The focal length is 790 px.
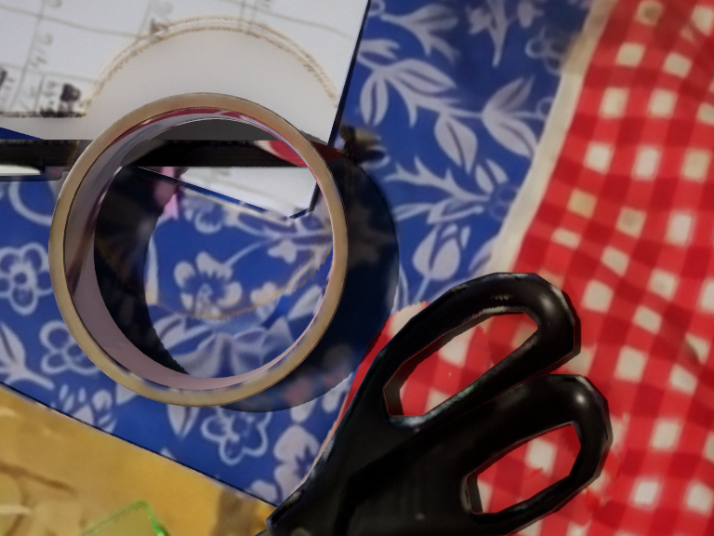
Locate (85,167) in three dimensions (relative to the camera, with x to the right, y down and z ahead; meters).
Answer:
(-0.081, -0.030, 0.234)

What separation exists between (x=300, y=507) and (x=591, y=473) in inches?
3.58

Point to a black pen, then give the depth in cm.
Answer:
(284,154), 26.1 cm

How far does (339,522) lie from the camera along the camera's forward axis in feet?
0.771

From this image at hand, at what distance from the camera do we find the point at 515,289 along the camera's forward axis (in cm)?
25.5

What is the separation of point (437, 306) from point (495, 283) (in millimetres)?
21

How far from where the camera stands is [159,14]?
0.277 meters

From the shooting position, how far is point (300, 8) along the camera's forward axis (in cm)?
28.0

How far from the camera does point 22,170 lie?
0.258 m

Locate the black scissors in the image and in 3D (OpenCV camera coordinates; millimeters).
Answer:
(411, 461), at (17, 59, 241)

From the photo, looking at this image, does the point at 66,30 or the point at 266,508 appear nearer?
the point at 266,508

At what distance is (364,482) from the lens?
23.8cm

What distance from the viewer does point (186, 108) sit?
0.781ft

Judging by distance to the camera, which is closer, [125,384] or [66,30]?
[125,384]

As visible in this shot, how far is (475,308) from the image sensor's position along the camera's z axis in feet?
0.829

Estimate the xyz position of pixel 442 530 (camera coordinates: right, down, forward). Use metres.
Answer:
(0.026, 0.079, 0.237)

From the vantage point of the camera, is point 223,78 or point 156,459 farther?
point 223,78

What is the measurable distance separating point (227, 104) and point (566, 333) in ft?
0.422

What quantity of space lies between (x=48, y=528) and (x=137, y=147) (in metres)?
0.122
